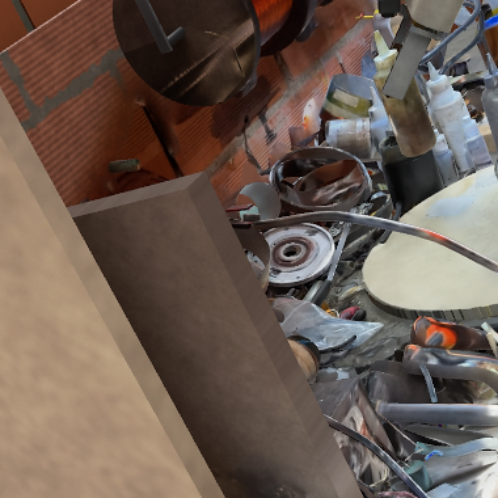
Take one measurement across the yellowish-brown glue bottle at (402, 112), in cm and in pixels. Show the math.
Actual size ≈ 4.4 cm
Edges: (388, 118), (424, 104)
Apparent size = sqrt((424 - 388)^2 + (118 - 104)^2) = 39 px
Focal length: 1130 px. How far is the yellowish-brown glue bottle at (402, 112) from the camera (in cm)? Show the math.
Depth = focal length * actual size / apparent size = 1130 * 4.4 / 39 = 127.5 cm
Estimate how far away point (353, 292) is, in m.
1.30
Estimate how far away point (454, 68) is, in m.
1.68
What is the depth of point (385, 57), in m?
1.31
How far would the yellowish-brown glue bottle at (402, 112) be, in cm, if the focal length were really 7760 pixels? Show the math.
Depth = focal length * actual size / apparent size = 7760 * 4.4 / 39 = 875.5 cm
